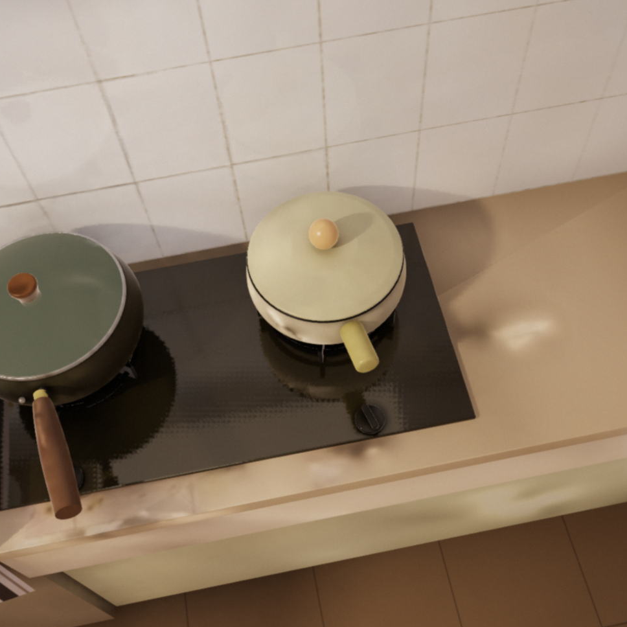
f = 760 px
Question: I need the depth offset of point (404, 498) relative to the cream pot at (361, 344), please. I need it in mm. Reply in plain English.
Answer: I'd say 189 millimetres.

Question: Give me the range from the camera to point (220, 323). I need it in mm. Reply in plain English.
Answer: Its depth is about 1264 millimetres.

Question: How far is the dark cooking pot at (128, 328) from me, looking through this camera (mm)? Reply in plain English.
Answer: Its depth is about 1096 millimetres.

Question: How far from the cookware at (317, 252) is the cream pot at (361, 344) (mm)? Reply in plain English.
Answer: Roughly 156 millimetres in a straight line.

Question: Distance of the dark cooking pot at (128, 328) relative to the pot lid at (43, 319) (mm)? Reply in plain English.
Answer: It's about 117 millimetres.

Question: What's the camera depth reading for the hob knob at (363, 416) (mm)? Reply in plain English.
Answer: The hob knob at (363, 416) sits about 1159 millimetres away.

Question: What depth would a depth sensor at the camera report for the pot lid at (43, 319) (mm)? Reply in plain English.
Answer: The camera is 1054 millimetres from the pot lid at (43, 319).

